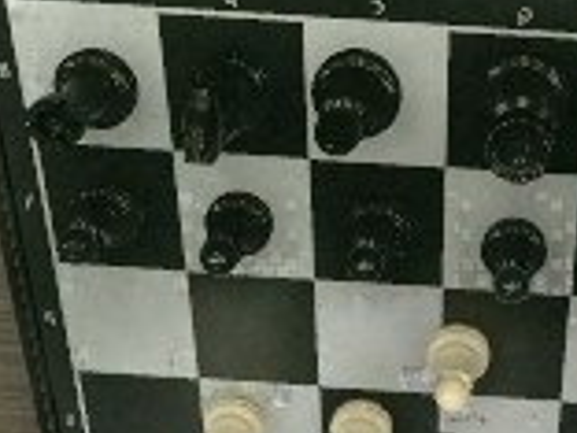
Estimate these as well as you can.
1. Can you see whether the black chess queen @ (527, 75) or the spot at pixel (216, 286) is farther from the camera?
the spot at pixel (216, 286)
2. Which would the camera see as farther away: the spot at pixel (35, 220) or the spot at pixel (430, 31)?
the spot at pixel (35, 220)
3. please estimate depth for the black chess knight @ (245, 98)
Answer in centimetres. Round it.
23cm
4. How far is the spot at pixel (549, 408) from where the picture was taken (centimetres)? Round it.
26cm
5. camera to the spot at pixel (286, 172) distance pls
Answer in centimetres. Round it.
25cm
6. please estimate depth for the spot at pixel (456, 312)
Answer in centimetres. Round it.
26cm
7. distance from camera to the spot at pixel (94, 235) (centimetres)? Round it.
25cm
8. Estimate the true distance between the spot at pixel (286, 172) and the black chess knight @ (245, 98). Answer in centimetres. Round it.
2cm
